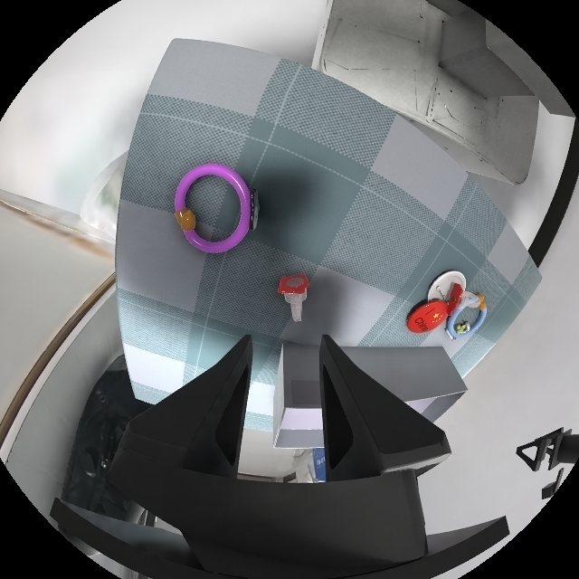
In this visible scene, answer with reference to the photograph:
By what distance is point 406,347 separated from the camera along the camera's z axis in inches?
8.42

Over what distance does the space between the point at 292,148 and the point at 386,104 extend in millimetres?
265

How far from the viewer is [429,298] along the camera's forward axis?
0.177 meters

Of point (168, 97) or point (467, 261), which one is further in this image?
point (467, 261)

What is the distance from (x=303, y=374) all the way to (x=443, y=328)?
15.9 centimetres

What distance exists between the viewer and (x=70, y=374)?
0.246 meters

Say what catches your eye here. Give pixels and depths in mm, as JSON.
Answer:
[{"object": "red round badge", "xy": [431, 310], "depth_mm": 176}, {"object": "purple bangle", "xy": [251, 200], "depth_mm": 121}, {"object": "light blue bangle", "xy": [450, 331], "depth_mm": 198}]

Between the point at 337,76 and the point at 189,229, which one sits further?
the point at 337,76

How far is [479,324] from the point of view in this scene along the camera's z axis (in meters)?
0.197

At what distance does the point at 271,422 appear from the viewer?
302 millimetres

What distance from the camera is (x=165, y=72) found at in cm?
8.2

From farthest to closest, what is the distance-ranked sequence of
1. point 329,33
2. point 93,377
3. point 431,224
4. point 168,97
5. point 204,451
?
point 93,377 > point 329,33 > point 431,224 > point 168,97 > point 204,451

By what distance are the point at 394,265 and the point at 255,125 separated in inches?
5.41

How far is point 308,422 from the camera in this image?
0.752 ft

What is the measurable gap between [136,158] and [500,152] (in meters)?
0.562

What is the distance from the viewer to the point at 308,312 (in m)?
0.185

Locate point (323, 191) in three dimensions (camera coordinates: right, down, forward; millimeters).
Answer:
(21, -61, 133)

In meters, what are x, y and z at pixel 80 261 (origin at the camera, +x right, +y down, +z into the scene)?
(-0.490, -0.067, 0.383)
